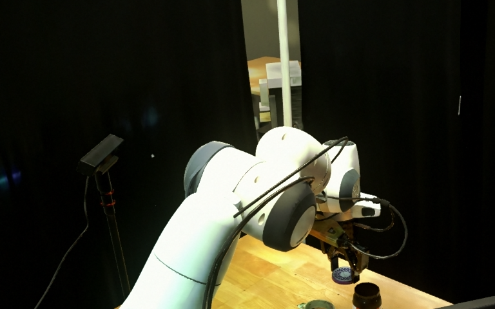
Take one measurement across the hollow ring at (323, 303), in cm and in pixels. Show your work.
Real size ≈ 8.7 cm
Edges: (299, 304), (332, 304)
Size in pixels = 332 − 299 = 33 px
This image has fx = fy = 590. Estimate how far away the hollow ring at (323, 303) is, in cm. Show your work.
Distance = focal length × real size ÷ size in pixels = 590 × 8.7 ÷ 33 = 155.5 cm
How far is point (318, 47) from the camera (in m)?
1.78
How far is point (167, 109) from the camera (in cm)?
172.1
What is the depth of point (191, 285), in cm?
79.6
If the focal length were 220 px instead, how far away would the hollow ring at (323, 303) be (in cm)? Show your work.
Distance = focal length × real size ÷ size in pixels = 220 × 8.7 ÷ 33 = 58.0 cm
